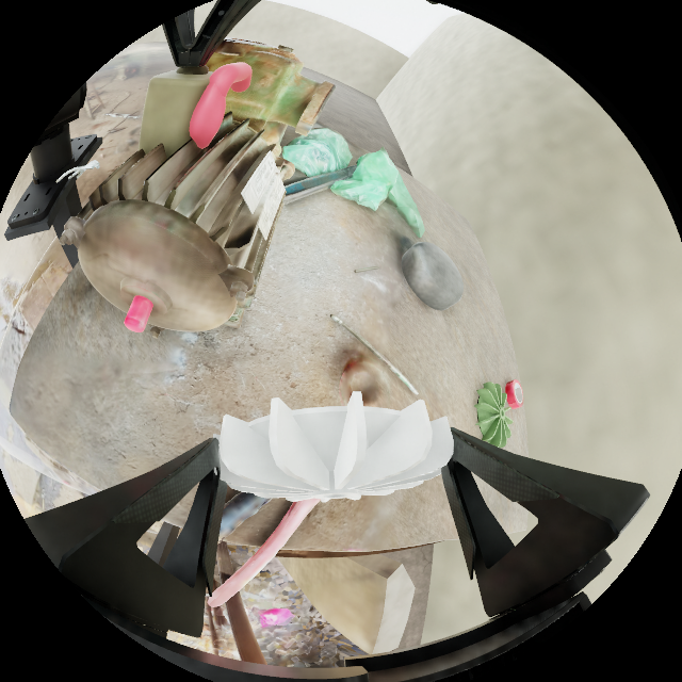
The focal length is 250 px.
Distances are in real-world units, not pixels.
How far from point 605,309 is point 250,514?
58.66 inches

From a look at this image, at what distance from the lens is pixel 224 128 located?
107 mm

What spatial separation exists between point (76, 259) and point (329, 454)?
516 mm

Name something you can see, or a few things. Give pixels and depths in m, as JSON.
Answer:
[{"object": "green plastic bag", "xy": [379, 185], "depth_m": 0.353}, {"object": "white impeller", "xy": [305, 441], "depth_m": 0.078}, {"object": "electric motor", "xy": [156, 229], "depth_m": 0.073}, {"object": "green impeller", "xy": [491, 408], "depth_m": 0.318}, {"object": "pliers", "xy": [248, 569], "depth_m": 0.115}]

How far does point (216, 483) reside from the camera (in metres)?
0.076

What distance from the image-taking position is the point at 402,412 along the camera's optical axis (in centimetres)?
8.0

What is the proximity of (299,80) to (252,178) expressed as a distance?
0.108 metres

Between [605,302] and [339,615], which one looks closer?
[339,615]

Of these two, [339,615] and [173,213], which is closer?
[173,213]

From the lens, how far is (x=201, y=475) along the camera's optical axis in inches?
2.64

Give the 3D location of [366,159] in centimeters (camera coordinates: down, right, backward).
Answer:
(-30.9, 4.3, -34.8)

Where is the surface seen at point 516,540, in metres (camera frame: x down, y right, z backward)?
(1.058, 0.928, -0.789)

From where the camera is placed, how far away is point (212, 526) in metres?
0.064

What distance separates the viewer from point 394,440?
7.8 centimetres

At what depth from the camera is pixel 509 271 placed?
1.304 m

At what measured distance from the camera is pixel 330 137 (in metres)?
0.345

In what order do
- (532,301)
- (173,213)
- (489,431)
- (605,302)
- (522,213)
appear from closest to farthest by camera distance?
(173,213) < (489,431) < (605,302) < (532,301) < (522,213)

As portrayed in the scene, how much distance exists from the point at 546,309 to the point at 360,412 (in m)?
1.505
